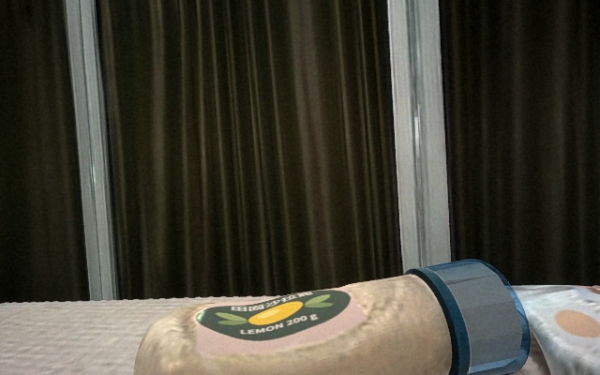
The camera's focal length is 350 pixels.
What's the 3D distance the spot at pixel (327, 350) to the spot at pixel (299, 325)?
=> The spot at pixel (327, 350) and the spot at pixel (299, 325) are 15 millimetres apart.
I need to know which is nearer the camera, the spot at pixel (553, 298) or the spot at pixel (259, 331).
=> Of the spot at pixel (553, 298) and the spot at pixel (259, 331), nearest the camera position is the spot at pixel (259, 331).
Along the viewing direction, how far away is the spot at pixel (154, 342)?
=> Along the camera's viewing axis, the spot at pixel (154, 342) is 125 millimetres out.
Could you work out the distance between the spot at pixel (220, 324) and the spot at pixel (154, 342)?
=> distance from the spot at pixel (220, 324) to the spot at pixel (154, 342) is roughly 24 millimetres
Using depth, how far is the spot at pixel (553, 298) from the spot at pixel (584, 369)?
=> Going straight from the spot at pixel (553, 298) to the spot at pixel (584, 369) covers 58 millimetres.
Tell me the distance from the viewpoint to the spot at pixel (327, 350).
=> The estimated depth of the spot at pixel (327, 350) from the camera is 122 millimetres.
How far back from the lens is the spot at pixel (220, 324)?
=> Seen from the camera, the spot at pixel (220, 324) lies at a depth of 136 millimetres.
